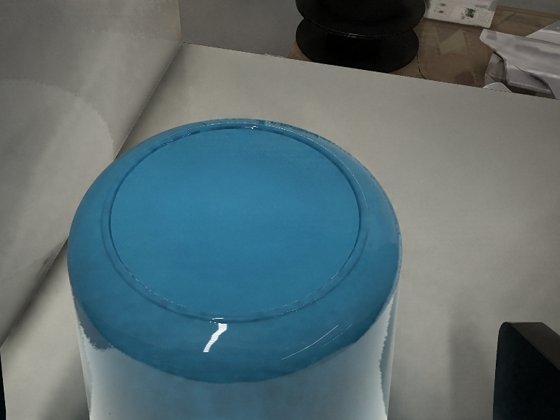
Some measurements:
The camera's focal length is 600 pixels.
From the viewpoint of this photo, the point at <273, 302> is 8.8 centimeters away.
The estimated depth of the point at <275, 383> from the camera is 8.6 centimeters.
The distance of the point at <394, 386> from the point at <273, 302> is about 9.7 centimeters.
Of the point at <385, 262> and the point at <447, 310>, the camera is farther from the point at <447, 310>.
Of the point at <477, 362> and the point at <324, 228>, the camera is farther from the point at <477, 362>.
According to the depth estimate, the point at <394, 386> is 17.1 centimeters from the camera.
